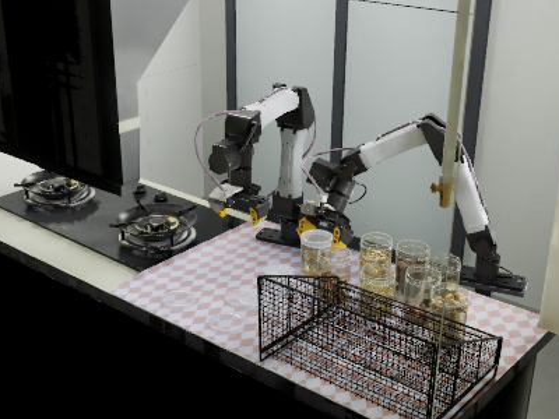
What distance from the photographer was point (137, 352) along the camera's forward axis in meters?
2.011

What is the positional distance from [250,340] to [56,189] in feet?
3.417

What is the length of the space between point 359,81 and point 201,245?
5.765ft

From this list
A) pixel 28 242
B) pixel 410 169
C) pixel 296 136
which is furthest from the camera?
pixel 410 169

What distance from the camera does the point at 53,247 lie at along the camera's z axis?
7.336 feet

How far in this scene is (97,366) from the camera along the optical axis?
84.93 inches

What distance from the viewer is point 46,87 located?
1.924 meters

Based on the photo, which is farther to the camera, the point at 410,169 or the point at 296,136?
the point at 410,169

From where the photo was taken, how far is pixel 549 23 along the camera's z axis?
10.151 ft

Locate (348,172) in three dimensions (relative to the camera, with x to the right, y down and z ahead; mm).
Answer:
(179, -96, 2034)

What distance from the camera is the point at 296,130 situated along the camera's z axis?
6.940 feet

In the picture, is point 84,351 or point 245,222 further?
point 245,222

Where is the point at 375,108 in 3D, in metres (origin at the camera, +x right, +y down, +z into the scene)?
(0.454, -0.480, 3.722)

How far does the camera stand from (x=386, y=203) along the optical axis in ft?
12.633

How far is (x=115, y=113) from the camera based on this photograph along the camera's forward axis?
1.788m

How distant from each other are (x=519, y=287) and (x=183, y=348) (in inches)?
34.07

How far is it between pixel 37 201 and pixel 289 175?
86.4 centimetres
